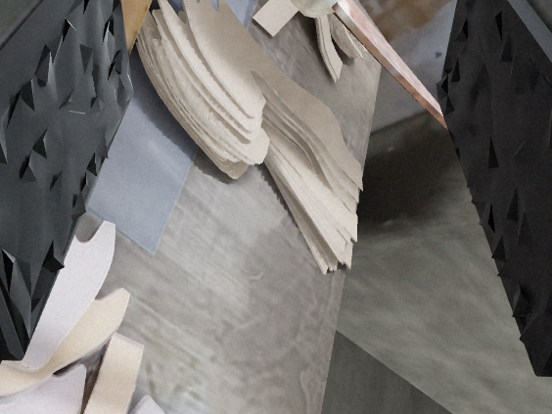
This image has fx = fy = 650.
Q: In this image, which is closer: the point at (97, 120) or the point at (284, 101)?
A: the point at (97, 120)
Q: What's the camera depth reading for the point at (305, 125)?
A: ~521 millimeters
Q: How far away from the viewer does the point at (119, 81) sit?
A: ~88 millimeters
